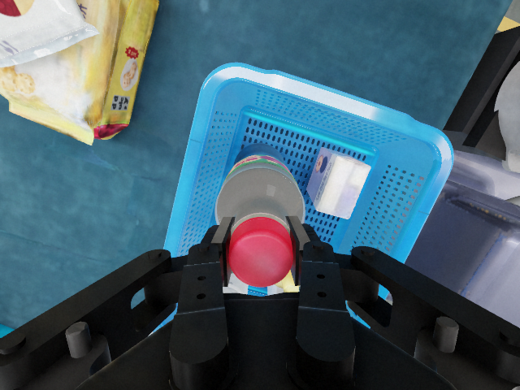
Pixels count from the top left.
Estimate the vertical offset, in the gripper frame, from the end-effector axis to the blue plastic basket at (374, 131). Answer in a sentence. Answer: The gripper's vertical error to the blue plastic basket at (374, 131), expressed in its own frame, is 4.9 cm up.
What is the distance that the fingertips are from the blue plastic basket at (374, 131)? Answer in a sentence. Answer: The Euclidean distance from the gripper fingertips to the blue plastic basket at (374, 131) is 21.9 cm.
